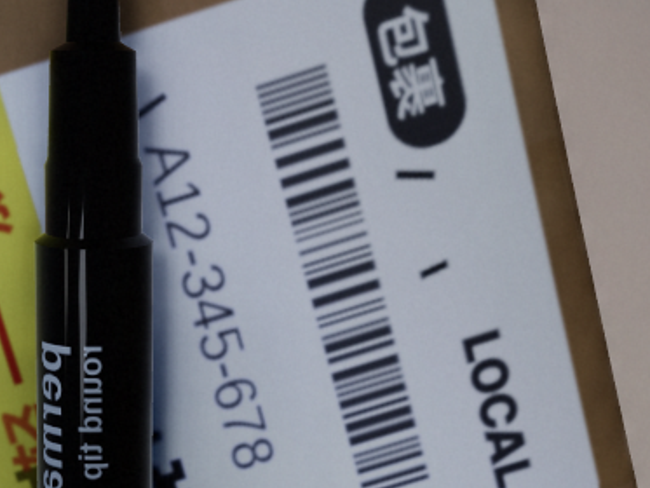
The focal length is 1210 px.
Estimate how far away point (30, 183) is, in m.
0.149
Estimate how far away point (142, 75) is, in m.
0.147
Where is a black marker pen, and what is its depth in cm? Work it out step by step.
Pixel: (79, 323)
Opposite edges: (35, 326), (153, 326)
Span in pixels = 153 - 35 = 118 px
Physical span: about 1.4 cm
Depth = focal length * physical span / span in pixels = 1210 * 1.4 / 118 = 14.4 cm
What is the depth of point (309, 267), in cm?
15.2
